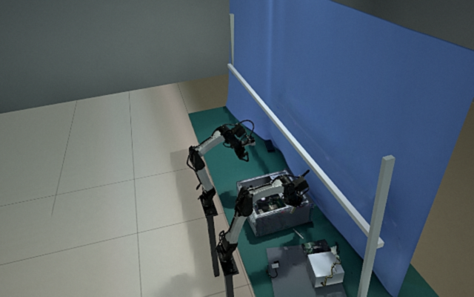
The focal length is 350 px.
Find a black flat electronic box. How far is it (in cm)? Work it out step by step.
Location: (325, 245)
Endpoints: (303, 250), (328, 244)
Span in pixels = √((328 − 303)² + (250 − 244)²) = 26 px
Physical span ≈ 14.9 cm
Depth = focal length × physical span / span in pixels = 350 × 14.9 / 26 = 200.6 cm
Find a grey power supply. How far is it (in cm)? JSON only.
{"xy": [316, 272], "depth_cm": 176.3}
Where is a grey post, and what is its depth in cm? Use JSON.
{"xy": [374, 227], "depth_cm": 136.8}
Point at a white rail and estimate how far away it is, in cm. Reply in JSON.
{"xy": [341, 198], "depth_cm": 166.5}
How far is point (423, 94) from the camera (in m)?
1.270
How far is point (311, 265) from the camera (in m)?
1.802
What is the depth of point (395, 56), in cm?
135.2
